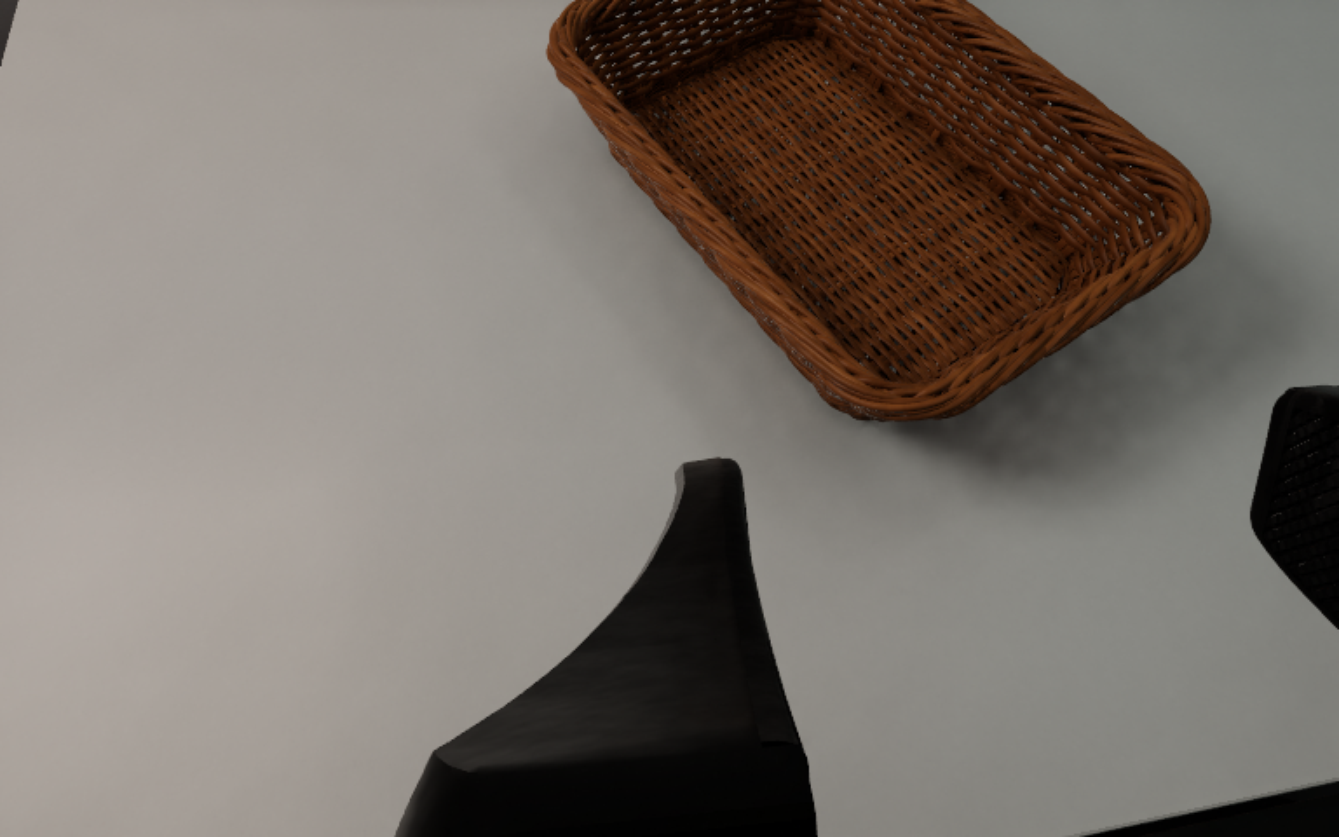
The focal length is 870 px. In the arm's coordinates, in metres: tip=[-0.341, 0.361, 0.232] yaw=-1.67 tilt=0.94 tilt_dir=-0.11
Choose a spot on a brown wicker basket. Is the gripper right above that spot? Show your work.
Brown wicker basket: pixel (1022, 349)
Spot straight below the gripper: (818, 752)
Error right in the picture ≈ 0.096 m
Error up in the picture ≈ 0.131 m
Picture right, in the arm's axes = (cos(yaw), sin(yaw)) = (cos(-1.67), sin(-1.67)) = (-0.099, -0.995)
Picture up, in the arm's axes = (-sin(yaw), cos(yaw)) = (0.995, -0.099)
Move = error right × picture right + error up × picture up = 0.096 × (-0.099, -0.995) + 0.131 × (0.995, -0.099) = (0.121, -0.108) m
New position = tip + move = (-0.341, 0.361) + (0.121, -0.108) = (-0.220, 0.253) m
Distance to move = √(0.121² + (-0.108)²) = 0.162 m
Lined up (within 0.02 m)? 0.162 ≥ 0.02, so no
